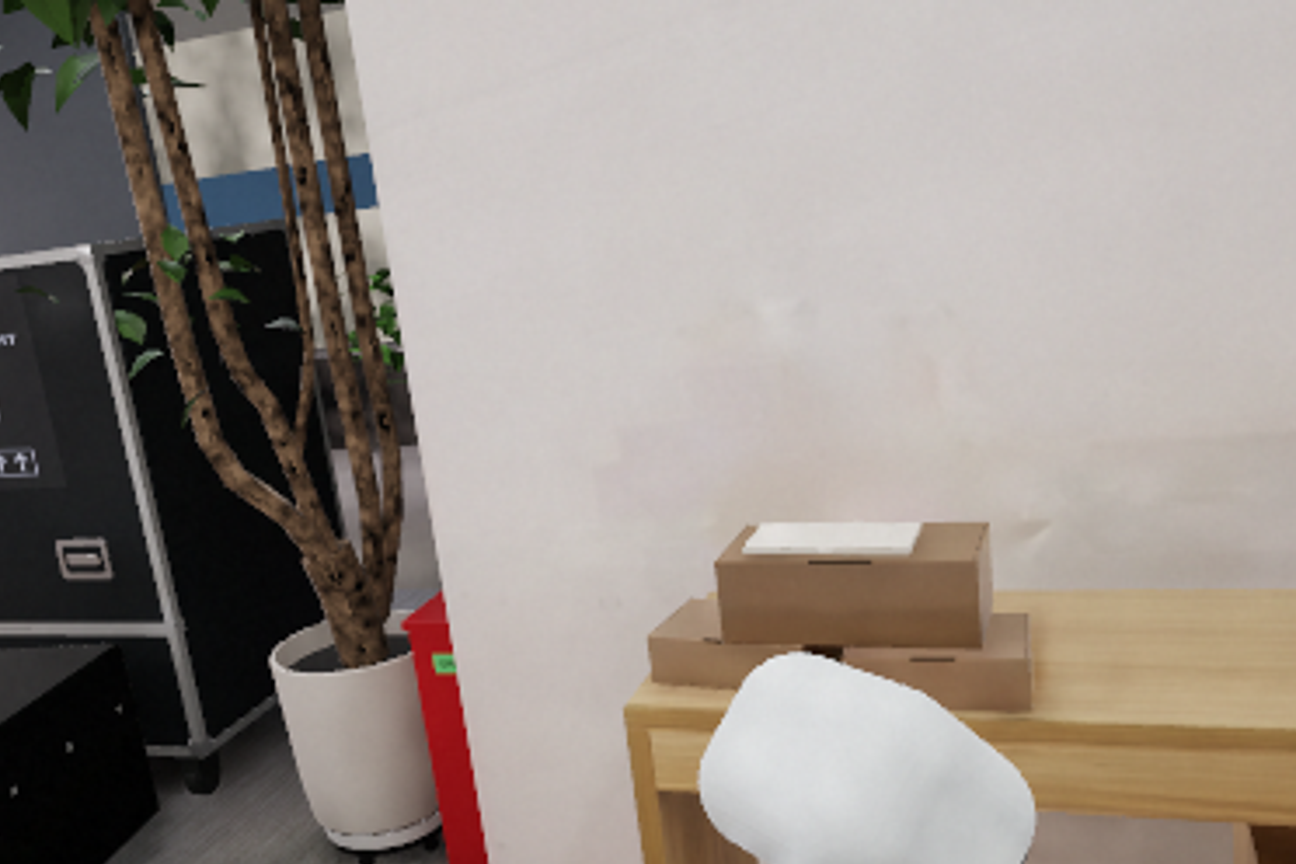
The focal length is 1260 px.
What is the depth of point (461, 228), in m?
2.05
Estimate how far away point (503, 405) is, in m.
2.11
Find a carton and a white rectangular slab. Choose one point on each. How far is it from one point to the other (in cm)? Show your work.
Carton: at (924, 600), depth ≈ 132.8 cm
White rectangular slab: at (890, 534), depth ≈ 138.9 cm
Offset across the image ≈ 7.1 cm
Depth offset = 138.9 − 132.8 = 6.1 cm
Total distance = √(offset across the image² + depth offset²) = √(7.1² + 6.1²) = 9.4 cm
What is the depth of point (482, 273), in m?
2.06
